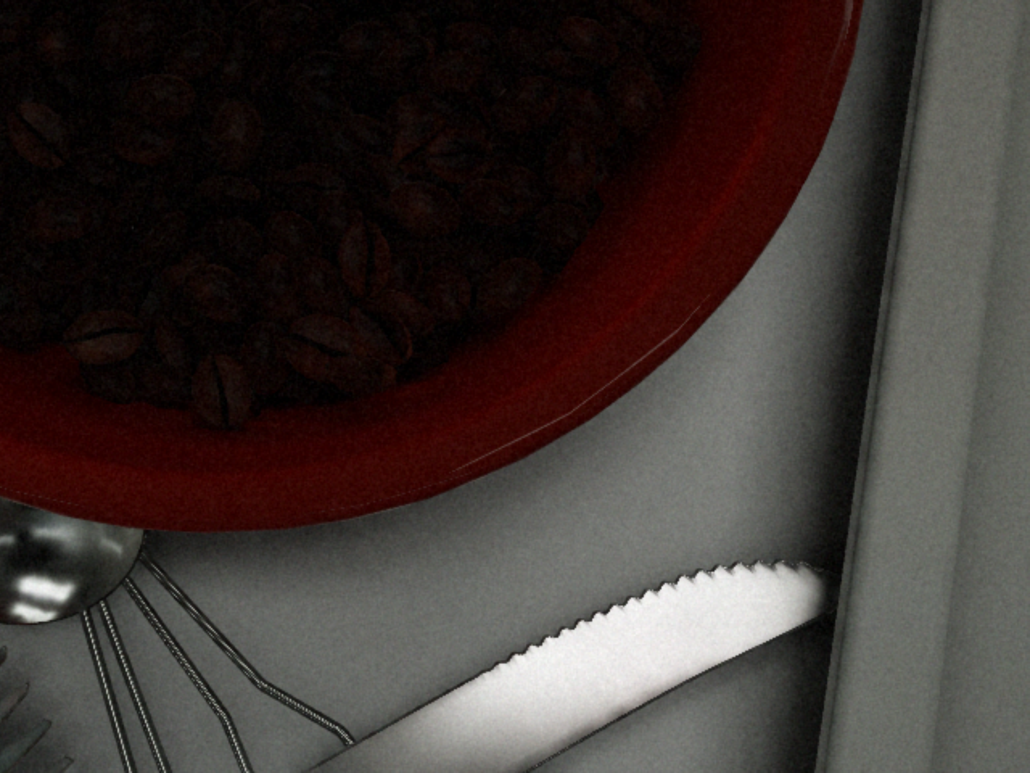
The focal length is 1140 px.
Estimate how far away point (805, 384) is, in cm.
18.6
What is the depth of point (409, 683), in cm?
18.1
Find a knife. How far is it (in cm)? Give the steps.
Pixel: (515, 698)
Edges: (550, 634), (601, 731)
Size in the image = sqrt((601 - 550)**2 + (731 - 634)**2) = 110 px
True size ~ 1.6 cm
Distance from the camera = focal length * true size / size in the image = 1140 * 1.6 / 110 = 16.6 cm
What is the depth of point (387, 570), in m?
0.186
